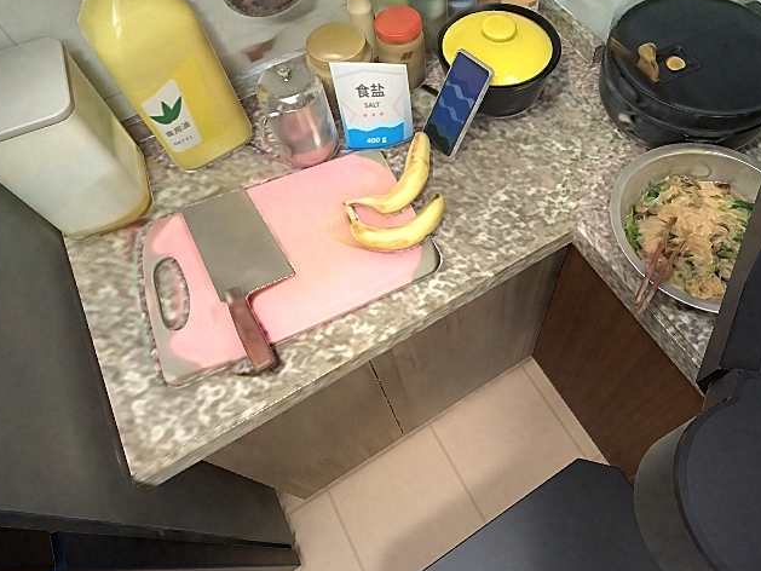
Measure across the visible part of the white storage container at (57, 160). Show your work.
Real span ~ 18.3 cm
Edges: (0, 182), (106, 105)
Span in pixels = sqrt((106 - 0)**2 + (182 - 105)**2) = 131 px
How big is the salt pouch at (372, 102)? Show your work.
Real span ~ 11.9 cm
Edges: (338, 107), (409, 98)
Span in pixels = sqrt((409 - 338)**2 + (107 - 98)**2) = 72 px
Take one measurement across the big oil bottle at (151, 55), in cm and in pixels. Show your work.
Real span ~ 14.2 cm
Edges: (116, 82), (199, 21)
Span in pixels = sqrt((199 - 116)**2 + (82 - 21)**2) = 103 px
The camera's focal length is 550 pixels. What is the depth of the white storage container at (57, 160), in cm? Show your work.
Distance = focal length * real span / span in pixels = 550 * 18.3 / 131 = 76.8 cm
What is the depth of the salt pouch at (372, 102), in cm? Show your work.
Distance = focal length * real span / span in pixels = 550 * 11.9 / 72 = 90.9 cm
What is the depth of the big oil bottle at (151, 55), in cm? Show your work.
Distance = focal length * real span / span in pixels = 550 * 14.2 / 103 = 75.8 cm
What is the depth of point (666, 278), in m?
0.799
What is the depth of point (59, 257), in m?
0.854
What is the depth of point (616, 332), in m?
0.966
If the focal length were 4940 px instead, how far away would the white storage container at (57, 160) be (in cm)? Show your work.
Distance = focal length * real span / span in pixels = 4940 * 18.3 / 131 = 690.1 cm
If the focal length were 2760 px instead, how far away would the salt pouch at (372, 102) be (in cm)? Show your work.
Distance = focal length * real span / span in pixels = 2760 * 11.9 / 72 = 456.2 cm
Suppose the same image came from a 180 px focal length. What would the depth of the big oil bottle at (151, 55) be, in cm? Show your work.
Distance = focal length * real span / span in pixels = 180 * 14.2 / 103 = 24.8 cm
